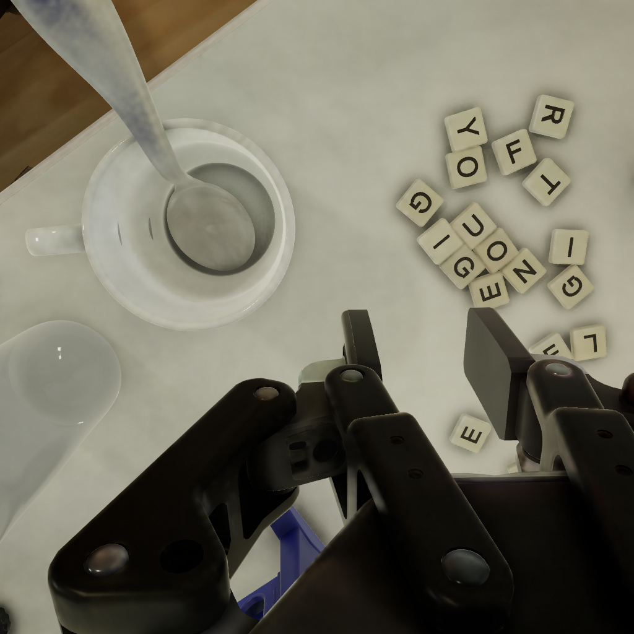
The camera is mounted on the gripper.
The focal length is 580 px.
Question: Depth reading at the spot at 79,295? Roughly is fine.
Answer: 33 cm

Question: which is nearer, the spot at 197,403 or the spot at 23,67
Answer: the spot at 197,403

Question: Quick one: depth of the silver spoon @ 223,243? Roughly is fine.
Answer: 31 cm

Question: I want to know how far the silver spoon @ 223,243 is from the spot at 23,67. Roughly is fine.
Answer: 76 cm

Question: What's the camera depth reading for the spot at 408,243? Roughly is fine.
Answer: 33 cm

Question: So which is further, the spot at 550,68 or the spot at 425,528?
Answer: the spot at 550,68

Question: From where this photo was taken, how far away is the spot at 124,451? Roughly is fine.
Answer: 35 cm

